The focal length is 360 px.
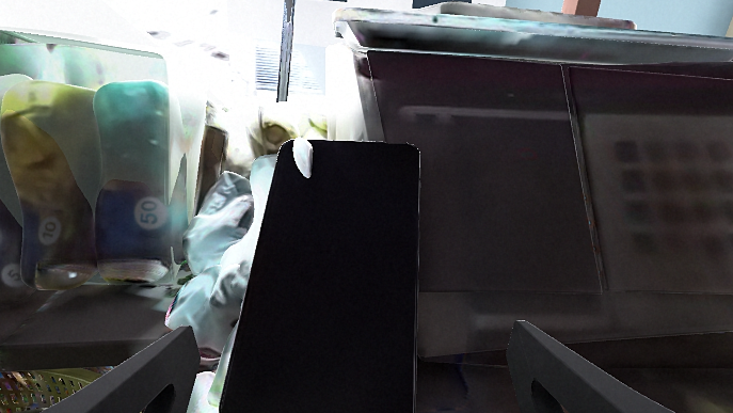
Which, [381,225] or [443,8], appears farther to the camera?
[443,8]

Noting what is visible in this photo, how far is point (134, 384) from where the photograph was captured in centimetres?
7.5

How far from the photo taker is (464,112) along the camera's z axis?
0.693 ft

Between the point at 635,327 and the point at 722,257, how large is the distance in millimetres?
65

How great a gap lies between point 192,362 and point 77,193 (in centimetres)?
34.8

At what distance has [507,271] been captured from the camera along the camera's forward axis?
188 mm

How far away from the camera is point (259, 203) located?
337 millimetres

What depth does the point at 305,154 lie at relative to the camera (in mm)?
185

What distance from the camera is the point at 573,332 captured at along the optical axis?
183 mm

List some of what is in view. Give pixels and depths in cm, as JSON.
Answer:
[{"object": "phone", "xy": [345, 315], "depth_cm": 15.9}]

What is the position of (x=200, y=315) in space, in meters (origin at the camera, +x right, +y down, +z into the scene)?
(-0.138, 0.090, 0.296)

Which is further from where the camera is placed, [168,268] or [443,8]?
[168,268]

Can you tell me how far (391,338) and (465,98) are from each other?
0.460 feet

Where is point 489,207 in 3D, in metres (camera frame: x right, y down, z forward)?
(0.066, 0.001, 0.198)

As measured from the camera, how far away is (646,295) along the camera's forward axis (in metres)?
0.19

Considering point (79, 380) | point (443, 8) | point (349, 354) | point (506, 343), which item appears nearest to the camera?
point (349, 354)

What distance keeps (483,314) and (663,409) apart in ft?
0.40

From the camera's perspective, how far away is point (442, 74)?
0.706 ft
